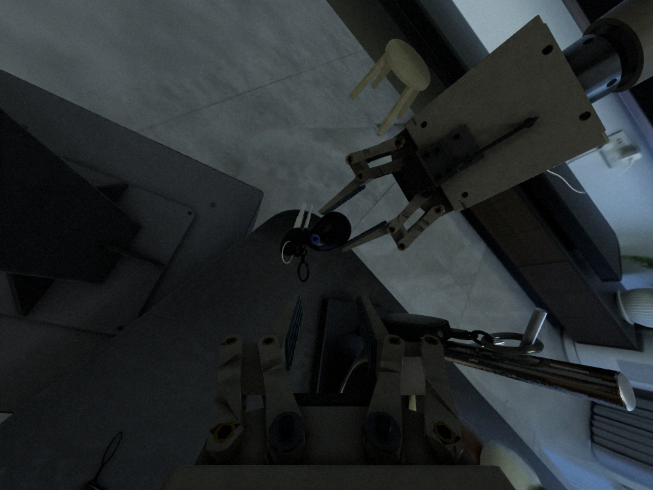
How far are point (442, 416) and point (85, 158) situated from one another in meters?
0.64

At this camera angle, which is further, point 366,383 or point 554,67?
point 366,383

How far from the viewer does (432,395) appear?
0.07m

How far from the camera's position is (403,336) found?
0.21m

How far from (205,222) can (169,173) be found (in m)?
0.13

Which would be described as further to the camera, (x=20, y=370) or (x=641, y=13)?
(x=20, y=370)

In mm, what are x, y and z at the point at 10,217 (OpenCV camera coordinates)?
(-290, -25, 184)

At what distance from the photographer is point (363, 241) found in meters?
0.21

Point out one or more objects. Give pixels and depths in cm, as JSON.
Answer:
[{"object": "small wooden stool", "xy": [414, 66], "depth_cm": 105.7}, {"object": "key stand", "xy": [556, 374], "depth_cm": 12.2}, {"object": "dark key case", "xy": [414, 327], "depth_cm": 20.4}]

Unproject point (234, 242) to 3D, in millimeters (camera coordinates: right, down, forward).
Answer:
(-212, -5, 460)

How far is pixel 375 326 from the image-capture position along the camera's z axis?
11.8cm

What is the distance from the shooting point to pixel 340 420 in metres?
0.07

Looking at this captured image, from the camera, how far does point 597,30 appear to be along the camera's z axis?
11.5cm

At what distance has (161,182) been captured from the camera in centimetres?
42.9

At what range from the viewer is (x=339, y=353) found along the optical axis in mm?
303

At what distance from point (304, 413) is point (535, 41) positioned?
0.720ft

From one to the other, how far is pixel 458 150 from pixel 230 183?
48.6 centimetres

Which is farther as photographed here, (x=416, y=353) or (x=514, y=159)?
(x=514, y=159)
